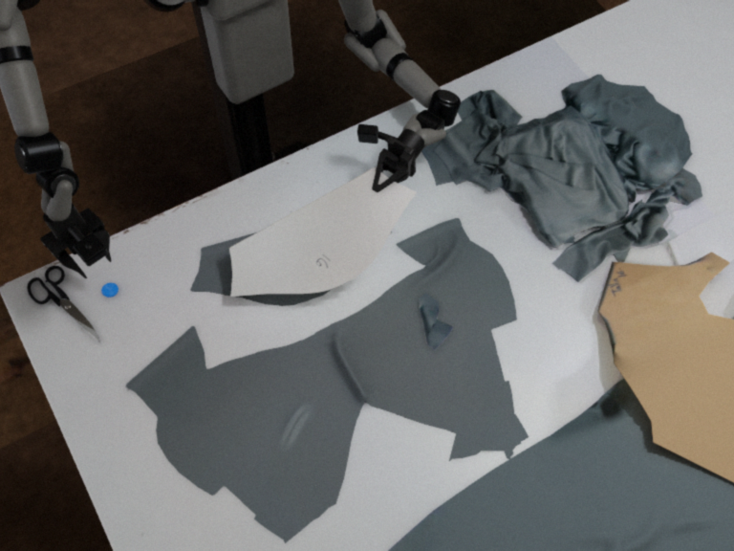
Input: between the bunched grey fabric at (628, 122) and point (264, 489) which is further from camera
Reply in plain English.
Output: Farther: the bunched grey fabric at (628, 122)
Input: Give me the range from the camera to point (615, 129). Reply in plain English.
Output: 1.82m from the camera.
Input: In this picture, how far from the camera is point (461, 425)? Reply in plain English.
Output: About 1.52m.
Input: Point (233, 104) or point (566, 533), farther from camera? Reply in plain English.
Output: It would be point (233, 104).
Input: Estimate the camera's range to point (355, 237). Reply in plain English.
Output: Approximately 1.62m.
Input: How far into the scene is point (433, 90), counting from the camera? Reply in plain English.
Output: I'd estimate 1.74m.
